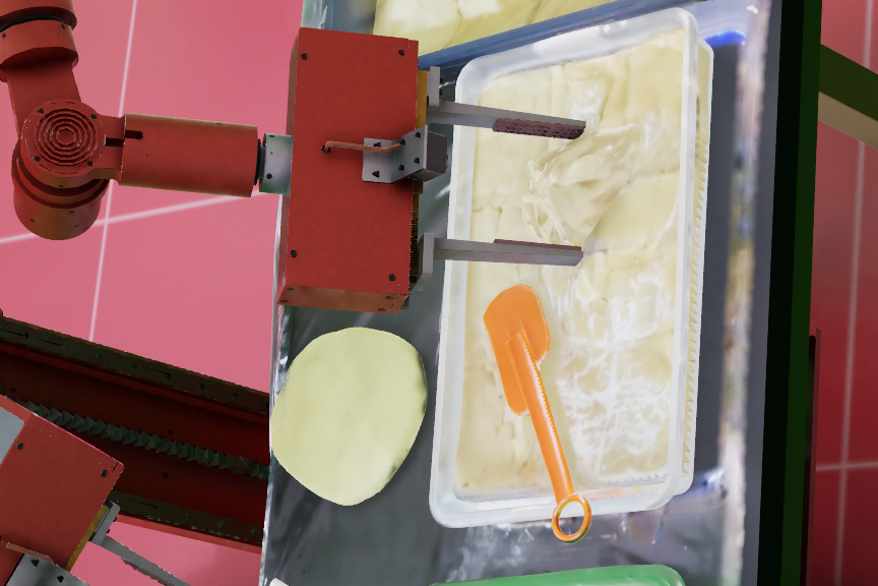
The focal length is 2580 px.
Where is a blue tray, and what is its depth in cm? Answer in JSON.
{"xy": [474, 45], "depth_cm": 165.7}
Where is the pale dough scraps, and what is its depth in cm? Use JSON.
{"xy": [581, 177], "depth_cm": 157.3}
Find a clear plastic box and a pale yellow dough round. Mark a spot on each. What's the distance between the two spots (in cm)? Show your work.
Clear plastic box: pixel (637, 495), depth ≈ 149.9 cm
Pale yellow dough round: pixel (374, 406), depth ≈ 170.1 cm
Gap across the image ≈ 17.0 cm
Depth gap = 170.1 − 149.9 = 20.2 cm
Distance = √(gap across the image² + depth gap²) = √(17.0² + 20.2²) = 26.4 cm
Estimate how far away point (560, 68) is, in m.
1.633
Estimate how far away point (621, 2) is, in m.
1.579
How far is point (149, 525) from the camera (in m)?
2.305
